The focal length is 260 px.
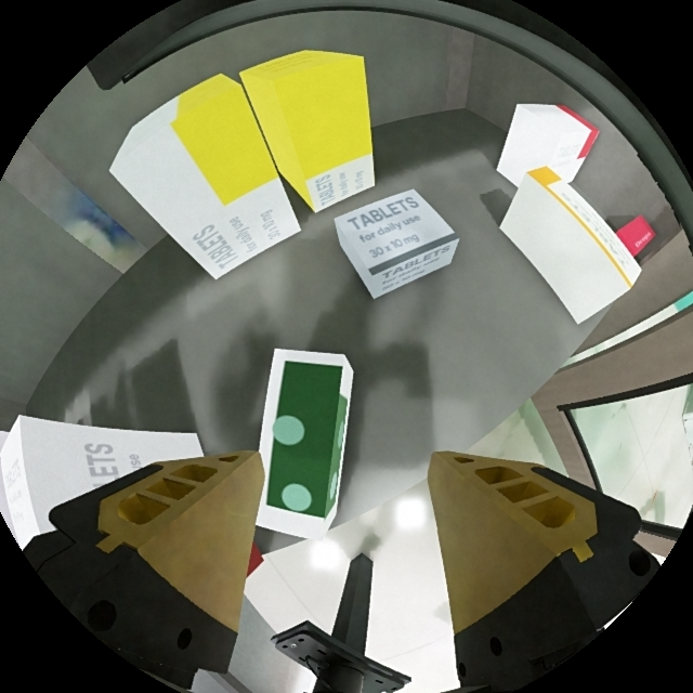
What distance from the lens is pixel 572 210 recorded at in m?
0.112

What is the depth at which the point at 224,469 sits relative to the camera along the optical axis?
6.3 centimetres

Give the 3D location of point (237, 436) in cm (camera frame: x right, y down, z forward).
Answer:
(-7.4, 6.2, 16.3)

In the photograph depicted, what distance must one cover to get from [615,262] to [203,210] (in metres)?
0.270

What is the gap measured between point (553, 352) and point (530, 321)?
3.0 cm

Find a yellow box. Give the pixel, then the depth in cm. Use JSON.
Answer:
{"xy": [308, 132], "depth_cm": 13.7}

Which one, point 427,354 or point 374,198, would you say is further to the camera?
point 374,198

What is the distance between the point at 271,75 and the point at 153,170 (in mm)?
94

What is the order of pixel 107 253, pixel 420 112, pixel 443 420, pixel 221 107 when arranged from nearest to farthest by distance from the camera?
pixel 221 107 < pixel 443 420 < pixel 107 253 < pixel 420 112

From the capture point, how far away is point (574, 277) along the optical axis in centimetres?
13.6

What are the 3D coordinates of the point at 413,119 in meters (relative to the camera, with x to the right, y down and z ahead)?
(0.088, -0.298, 0.250)

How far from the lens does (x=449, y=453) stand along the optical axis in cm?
7.8

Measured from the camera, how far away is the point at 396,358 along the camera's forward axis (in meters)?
0.165

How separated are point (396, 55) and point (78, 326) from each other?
52.6 cm

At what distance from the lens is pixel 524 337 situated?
0.516ft

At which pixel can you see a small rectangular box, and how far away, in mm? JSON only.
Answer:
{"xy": [402, 234], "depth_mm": 157}

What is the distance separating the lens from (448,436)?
5.79 inches

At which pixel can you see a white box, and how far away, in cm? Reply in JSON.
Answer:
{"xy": [545, 129], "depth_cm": 12.3}

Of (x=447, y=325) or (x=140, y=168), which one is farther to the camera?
(x=447, y=325)

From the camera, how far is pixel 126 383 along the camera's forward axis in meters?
0.189
